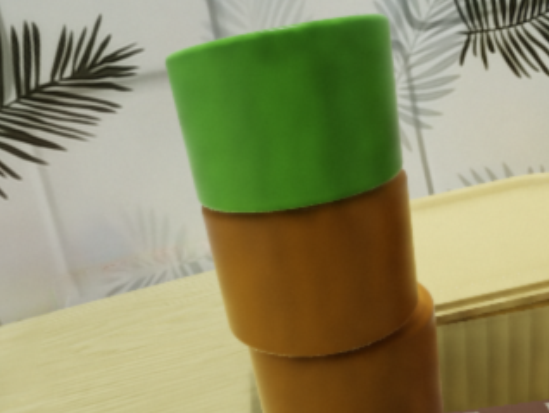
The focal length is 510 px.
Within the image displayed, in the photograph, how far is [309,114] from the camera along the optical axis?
4.10 inches

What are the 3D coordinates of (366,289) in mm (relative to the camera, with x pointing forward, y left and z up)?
(116, -21, -19)

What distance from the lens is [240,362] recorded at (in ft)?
1.105

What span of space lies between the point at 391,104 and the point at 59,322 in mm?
428

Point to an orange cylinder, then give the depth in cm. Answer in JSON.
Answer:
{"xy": [287, 310], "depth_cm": 11.6}

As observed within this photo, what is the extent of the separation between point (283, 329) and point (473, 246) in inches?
7.87

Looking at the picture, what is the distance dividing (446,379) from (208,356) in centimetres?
17.3

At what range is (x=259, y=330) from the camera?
0.400 feet

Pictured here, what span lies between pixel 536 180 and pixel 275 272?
31.4 centimetres

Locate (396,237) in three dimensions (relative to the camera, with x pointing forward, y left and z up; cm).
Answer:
(11.9, -2.9, -0.7)

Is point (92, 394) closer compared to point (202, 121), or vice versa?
point (202, 121)

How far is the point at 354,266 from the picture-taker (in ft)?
0.372

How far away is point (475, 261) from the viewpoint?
0.265m

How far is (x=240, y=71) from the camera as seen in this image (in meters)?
0.103

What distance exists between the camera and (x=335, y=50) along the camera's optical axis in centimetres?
10.3

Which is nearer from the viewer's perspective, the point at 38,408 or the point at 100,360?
the point at 38,408

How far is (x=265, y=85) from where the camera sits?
0.103 meters

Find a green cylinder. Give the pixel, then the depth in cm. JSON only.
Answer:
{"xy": [315, 142], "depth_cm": 10.5}
